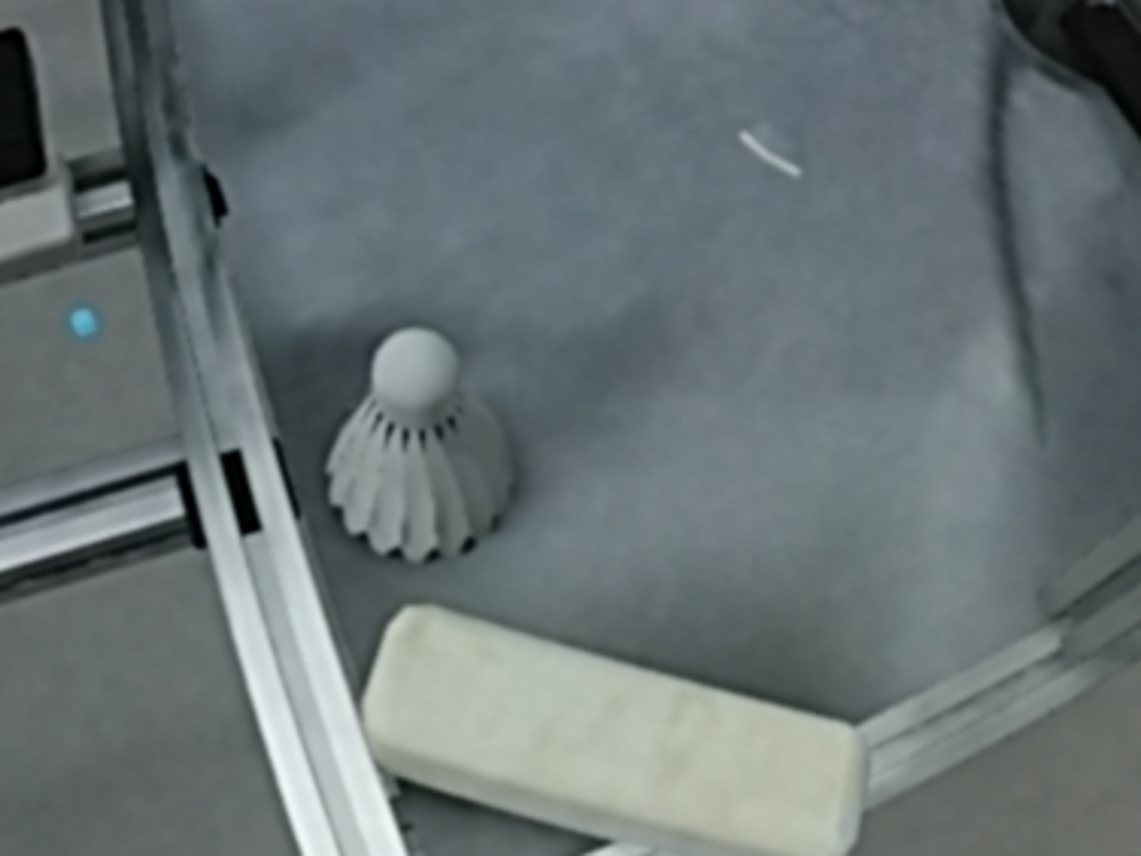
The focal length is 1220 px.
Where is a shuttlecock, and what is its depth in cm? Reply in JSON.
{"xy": [392, 514], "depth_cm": 38.1}
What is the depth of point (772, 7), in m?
0.560
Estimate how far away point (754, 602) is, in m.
0.411
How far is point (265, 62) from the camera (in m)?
0.492
